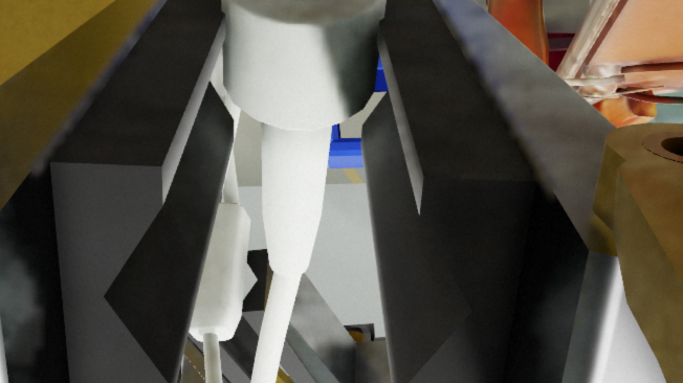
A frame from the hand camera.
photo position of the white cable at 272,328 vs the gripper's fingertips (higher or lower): Lower.
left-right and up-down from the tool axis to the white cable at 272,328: Left by 0.2 in; down by 1.7 in.
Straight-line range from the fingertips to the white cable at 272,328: 1.8 in.
